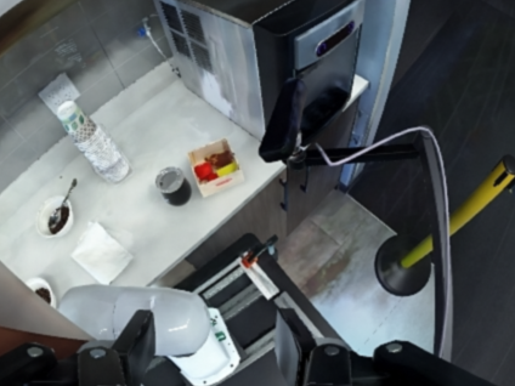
In which direction and by how much should the end effector translate sideways to align with pixel (129, 317), in mm? Positive means right.

-118

Tell me whether pixel (287, 123) is left or right of the end effector.

right

To get my fingers lined up with pixel (165, 312), which way and how far do I move sideways, in mm? Count right as positive.

-66

State the up/down offset of pixel (287, 123) from the gripper's pointing line in the end effector's frame. [mm] Count up as positive.

148

How far does the camera sit from pixel (129, 317), in mm?

377

how far forward must the claw go to be level with pixel (287, 123)
[mm]

308

How far does the arm still need to advance before the fingertips are even with pixel (165, 312), in mm?

266

